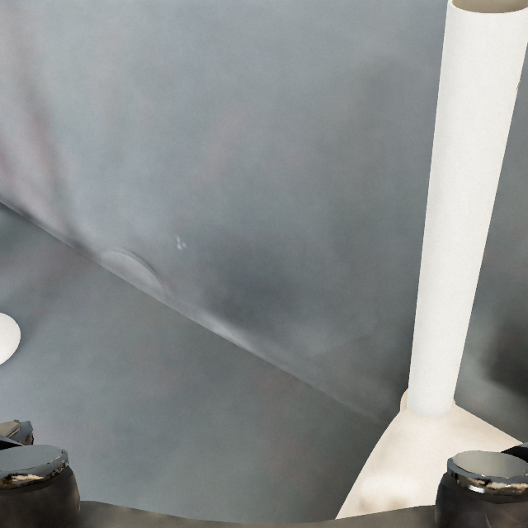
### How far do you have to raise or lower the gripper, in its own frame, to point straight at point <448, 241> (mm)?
up: 54 mm

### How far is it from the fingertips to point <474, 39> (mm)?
132 mm

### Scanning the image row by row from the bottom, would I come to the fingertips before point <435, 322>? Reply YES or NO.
YES

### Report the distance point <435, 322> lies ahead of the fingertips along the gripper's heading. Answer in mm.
124 mm

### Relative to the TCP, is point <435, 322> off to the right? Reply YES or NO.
YES

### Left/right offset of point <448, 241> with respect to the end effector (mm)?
right: 61 mm

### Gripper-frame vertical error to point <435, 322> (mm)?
up: 16 mm

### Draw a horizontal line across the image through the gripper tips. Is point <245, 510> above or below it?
below

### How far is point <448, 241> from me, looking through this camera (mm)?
217 mm

